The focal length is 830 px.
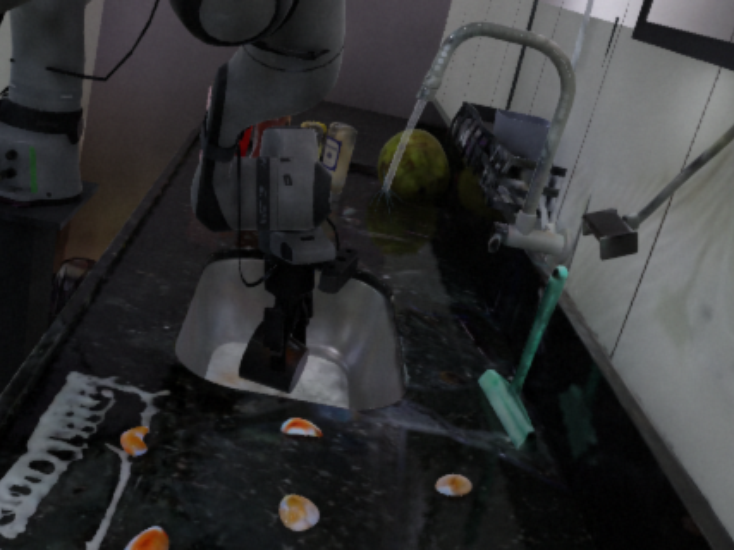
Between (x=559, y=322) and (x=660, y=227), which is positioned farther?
(x=559, y=322)

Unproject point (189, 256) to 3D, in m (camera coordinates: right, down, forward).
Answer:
(-0.272, -0.028, 1.263)

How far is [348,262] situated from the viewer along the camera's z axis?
118.2 centimetres

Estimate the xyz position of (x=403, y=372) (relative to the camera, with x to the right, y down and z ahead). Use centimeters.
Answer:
(4.8, 12.9, 109.7)

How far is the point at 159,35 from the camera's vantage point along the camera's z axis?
2.590 meters

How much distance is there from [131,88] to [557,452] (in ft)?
6.917

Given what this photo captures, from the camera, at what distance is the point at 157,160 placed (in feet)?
8.987

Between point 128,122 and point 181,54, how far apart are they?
291 mm

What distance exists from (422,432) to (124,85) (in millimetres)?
2053

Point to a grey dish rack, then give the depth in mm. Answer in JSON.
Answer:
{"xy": [483, 116], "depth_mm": 1611}

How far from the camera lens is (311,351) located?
4.622 feet

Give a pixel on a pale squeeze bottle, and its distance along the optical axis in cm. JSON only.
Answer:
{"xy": [336, 134], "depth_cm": 165.4}

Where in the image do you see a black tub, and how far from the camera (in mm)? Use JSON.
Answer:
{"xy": [256, 373], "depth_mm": 1233}

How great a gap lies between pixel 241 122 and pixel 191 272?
350 mm

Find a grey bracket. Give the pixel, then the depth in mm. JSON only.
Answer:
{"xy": [624, 234], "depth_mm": 736}

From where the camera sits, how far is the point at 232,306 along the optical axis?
137.1cm

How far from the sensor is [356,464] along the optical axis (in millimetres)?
857

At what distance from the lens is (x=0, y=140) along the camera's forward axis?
4.205 ft

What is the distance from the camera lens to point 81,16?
122.6 centimetres

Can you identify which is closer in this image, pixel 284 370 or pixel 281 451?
pixel 281 451

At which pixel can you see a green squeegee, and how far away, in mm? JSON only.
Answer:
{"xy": [492, 387], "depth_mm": 1060}

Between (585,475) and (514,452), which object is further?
(514,452)

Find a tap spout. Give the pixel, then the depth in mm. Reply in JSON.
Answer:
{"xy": [556, 243], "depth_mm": 1120}
